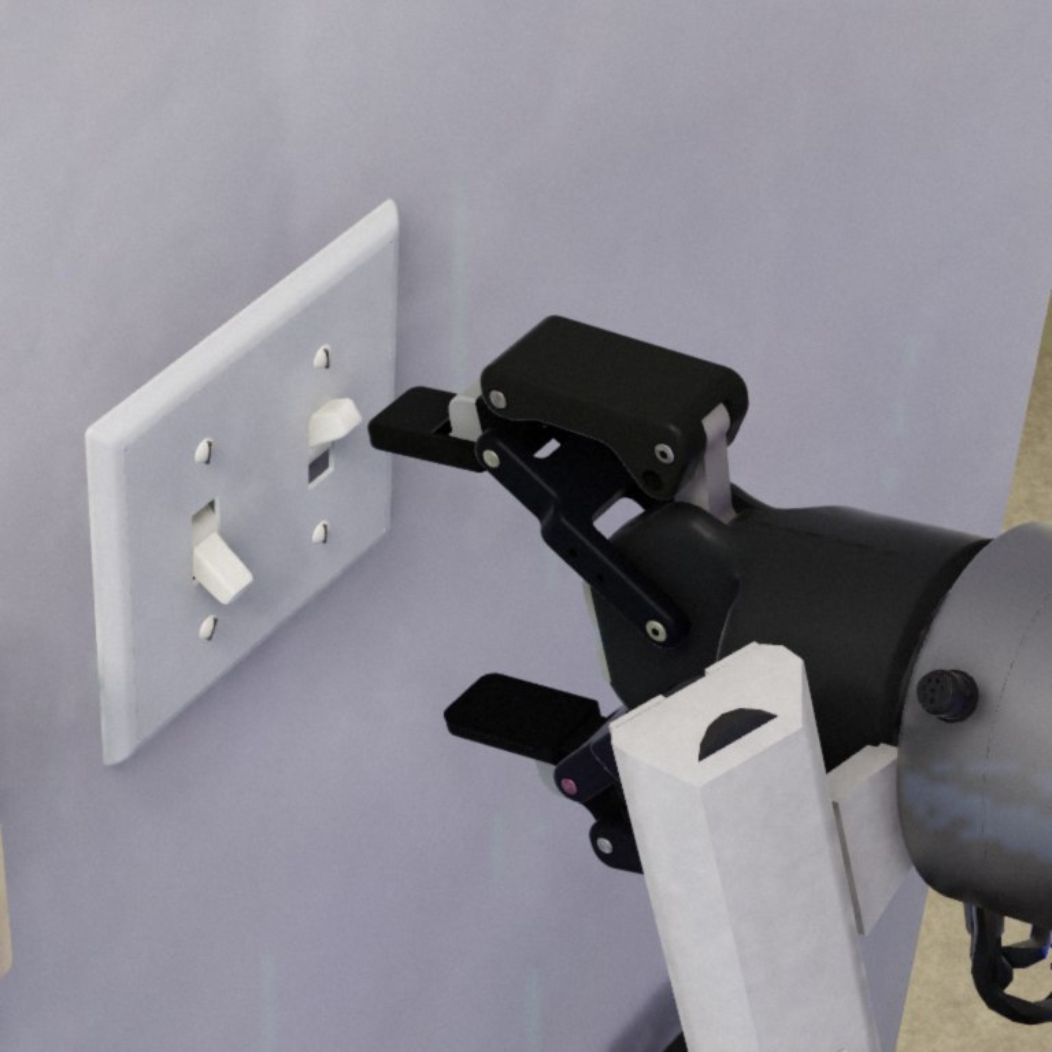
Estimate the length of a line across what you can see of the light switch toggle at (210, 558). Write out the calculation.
True size ≈ 1.0 cm
Endpoints: (193, 569), (228, 547)
Apparent size = sqrt((228 - 193)^2 + (569 - 547)^2) = 41 px
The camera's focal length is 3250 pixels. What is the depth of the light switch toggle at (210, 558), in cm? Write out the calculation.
Depth = focal length * true size / apparent size = 3250 * 1.0 / 41 = 79.3 cm
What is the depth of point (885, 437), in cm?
121.4
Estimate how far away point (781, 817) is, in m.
0.670
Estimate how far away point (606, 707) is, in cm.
110.0
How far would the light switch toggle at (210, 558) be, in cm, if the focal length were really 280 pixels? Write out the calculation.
Depth = focal length * true size / apparent size = 280 * 1.0 / 41 = 6.8 cm
